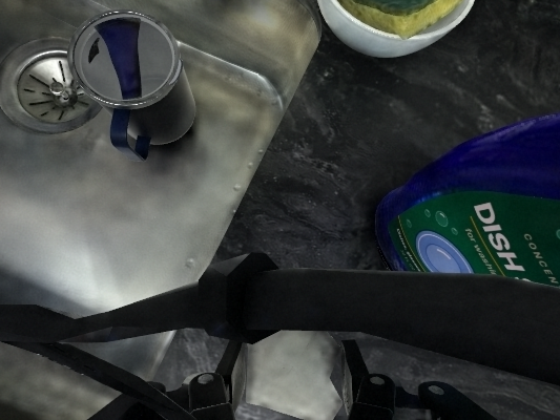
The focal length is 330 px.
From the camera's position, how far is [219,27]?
36.0cm

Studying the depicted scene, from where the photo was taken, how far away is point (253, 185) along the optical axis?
23.9 centimetres

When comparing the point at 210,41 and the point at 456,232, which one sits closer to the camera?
the point at 456,232

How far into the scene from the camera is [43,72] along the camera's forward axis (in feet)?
1.328

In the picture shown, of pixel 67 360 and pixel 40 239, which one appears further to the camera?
pixel 40 239

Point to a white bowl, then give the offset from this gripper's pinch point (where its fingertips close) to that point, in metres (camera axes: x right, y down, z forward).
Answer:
[351,26], offset (0.040, -0.195, 0.050)

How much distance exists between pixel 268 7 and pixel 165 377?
1.048 ft

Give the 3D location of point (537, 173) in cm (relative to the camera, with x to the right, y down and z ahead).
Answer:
(8.5, -1.2, 10.5)

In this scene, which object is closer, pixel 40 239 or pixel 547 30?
pixel 547 30

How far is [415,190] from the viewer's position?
0.177 meters

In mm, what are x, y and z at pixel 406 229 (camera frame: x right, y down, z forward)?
(76, 12, 194)

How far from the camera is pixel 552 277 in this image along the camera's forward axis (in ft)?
0.367

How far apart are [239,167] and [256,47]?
0.438ft

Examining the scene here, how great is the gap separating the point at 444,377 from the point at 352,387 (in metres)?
0.146

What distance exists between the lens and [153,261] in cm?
36.9

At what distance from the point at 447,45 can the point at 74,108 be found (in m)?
0.414

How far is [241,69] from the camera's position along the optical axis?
1.329 feet

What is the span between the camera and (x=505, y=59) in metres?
0.278
